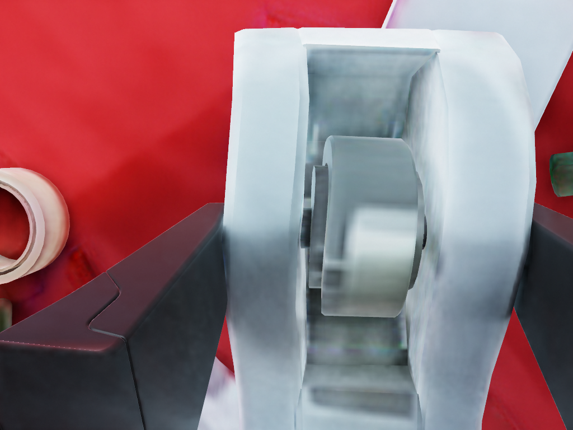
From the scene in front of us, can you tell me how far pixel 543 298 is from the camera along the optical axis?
9.3 centimetres

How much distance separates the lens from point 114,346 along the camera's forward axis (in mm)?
60

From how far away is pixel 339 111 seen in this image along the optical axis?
11.9cm

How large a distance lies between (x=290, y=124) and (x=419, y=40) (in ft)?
0.094

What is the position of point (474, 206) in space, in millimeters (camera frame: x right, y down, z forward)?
(30, -1, 93)

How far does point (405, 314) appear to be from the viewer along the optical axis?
13.0 centimetres

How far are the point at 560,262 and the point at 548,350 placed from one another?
1.6 cm

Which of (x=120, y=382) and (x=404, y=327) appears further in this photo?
(x=404, y=327)

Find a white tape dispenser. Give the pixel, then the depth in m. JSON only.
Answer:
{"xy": [320, 163], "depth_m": 0.127}

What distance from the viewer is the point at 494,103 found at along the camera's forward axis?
93mm

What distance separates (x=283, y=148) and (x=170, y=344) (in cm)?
3.6

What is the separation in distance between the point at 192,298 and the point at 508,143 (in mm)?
55

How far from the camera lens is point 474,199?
9.3 cm

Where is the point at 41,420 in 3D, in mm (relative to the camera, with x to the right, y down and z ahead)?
(-20, 17, 47)

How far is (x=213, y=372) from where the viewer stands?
193 millimetres

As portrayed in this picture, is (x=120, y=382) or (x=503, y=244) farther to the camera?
(x=503, y=244)

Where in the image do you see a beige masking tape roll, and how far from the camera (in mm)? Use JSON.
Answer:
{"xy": [48, 216], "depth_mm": 183}

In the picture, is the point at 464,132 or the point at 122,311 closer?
the point at 122,311

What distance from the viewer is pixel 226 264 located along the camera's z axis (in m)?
0.102
